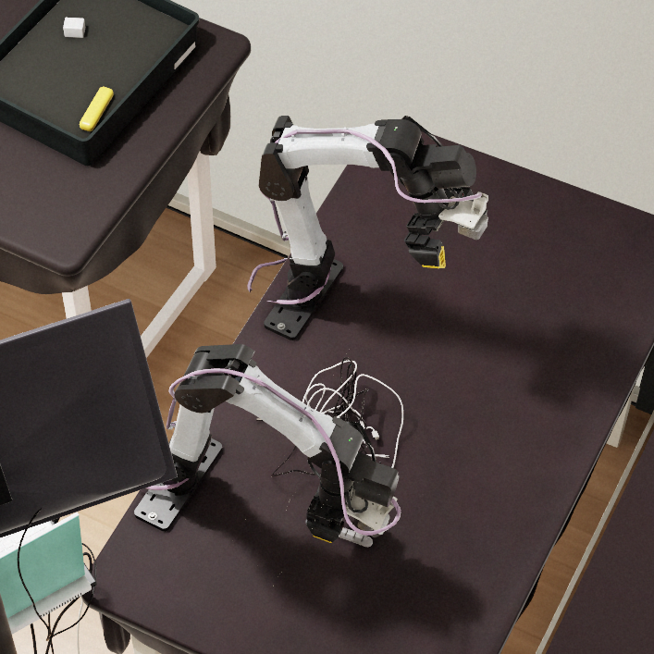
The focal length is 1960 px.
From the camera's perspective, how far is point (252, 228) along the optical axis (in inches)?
185.22

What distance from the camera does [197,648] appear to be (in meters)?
3.340

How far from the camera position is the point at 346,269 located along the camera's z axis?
12.426 feet

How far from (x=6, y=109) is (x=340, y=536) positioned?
1.143 m

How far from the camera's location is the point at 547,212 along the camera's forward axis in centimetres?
387.1

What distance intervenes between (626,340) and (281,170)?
77.8cm

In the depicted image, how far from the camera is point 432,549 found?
11.318ft

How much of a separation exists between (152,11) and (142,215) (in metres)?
0.444

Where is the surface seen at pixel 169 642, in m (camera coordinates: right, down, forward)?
(-0.268, 0.537, 3.361)

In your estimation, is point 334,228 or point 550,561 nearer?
point 334,228

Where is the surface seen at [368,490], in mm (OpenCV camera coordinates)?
(69, 270, 3235)

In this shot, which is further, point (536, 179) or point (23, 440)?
point (536, 179)

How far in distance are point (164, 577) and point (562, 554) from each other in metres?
1.165

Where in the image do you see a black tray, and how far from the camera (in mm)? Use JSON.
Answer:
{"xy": [123, 37], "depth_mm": 4036}

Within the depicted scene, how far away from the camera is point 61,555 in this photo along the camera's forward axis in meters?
3.173

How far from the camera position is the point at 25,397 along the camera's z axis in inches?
111.67

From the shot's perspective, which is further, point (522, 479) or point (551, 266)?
point (551, 266)

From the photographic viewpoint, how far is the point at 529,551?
344.4 cm
